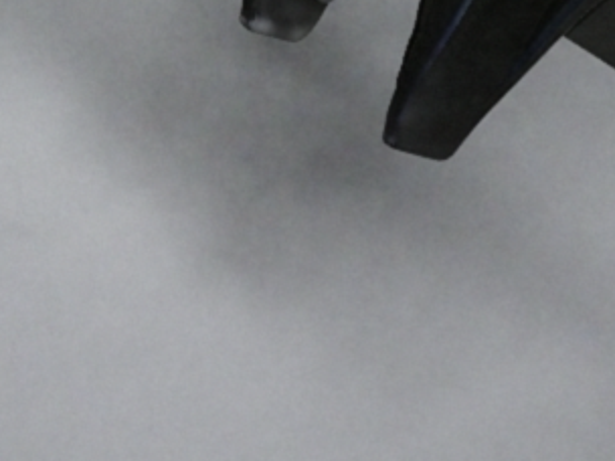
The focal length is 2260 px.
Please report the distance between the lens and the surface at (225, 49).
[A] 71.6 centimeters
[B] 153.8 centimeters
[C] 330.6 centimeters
[A] 71.6 centimeters

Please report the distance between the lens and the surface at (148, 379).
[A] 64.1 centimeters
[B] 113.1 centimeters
[A] 64.1 centimeters

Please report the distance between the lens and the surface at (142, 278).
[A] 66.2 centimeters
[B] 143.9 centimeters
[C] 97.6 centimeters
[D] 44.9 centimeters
[A] 66.2 centimeters

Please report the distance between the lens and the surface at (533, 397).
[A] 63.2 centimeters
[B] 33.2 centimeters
[A] 63.2 centimeters

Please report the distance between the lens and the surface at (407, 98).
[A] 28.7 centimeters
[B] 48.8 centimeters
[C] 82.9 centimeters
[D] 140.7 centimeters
[B] 48.8 centimeters

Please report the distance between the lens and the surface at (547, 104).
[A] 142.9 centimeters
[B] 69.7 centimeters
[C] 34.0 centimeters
[B] 69.7 centimeters

